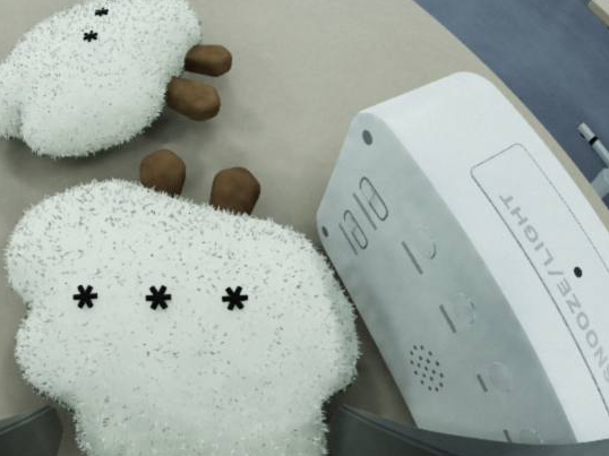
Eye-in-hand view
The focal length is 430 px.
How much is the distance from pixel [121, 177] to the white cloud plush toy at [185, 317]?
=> Approx. 9.1 centimetres
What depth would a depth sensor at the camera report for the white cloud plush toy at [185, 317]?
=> Approx. 9.1 centimetres
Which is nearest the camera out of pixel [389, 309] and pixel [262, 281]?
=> Pixel [262, 281]
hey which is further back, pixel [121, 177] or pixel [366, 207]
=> Pixel [121, 177]
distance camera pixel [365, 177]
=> Approx. 11.7 centimetres
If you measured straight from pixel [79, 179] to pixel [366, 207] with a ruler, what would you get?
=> Approx. 11.2 centimetres
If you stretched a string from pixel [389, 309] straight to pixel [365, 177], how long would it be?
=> Approx. 4.2 centimetres
